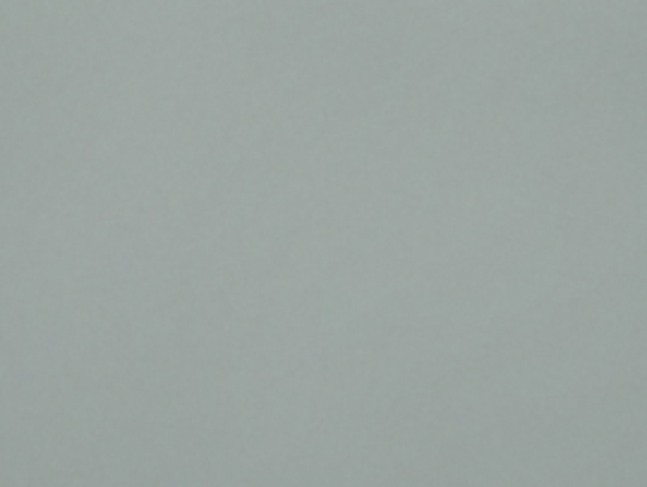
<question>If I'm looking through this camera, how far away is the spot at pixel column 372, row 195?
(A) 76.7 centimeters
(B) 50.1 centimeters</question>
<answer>B</answer>
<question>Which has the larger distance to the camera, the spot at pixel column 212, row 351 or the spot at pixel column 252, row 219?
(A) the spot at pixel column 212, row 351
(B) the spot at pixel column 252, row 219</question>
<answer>B</answer>
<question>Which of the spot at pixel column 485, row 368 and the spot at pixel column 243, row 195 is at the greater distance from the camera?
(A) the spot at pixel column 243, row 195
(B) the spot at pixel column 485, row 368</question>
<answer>A</answer>
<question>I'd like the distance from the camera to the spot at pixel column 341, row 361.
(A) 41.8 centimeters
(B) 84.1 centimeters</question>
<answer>A</answer>
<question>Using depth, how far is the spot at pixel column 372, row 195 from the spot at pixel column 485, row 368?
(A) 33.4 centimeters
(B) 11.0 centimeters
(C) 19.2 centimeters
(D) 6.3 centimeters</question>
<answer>B</answer>
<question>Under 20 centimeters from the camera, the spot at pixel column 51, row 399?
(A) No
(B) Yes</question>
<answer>A</answer>
